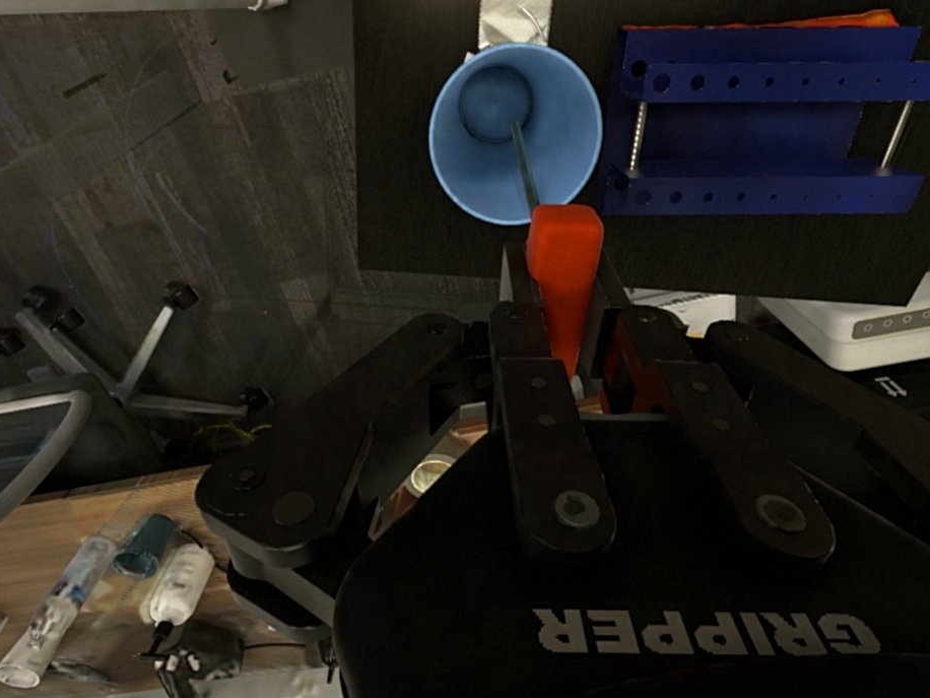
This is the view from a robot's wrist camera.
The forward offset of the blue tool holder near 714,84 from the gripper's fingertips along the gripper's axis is 20.4 centimeters.
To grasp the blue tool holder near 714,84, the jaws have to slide right.
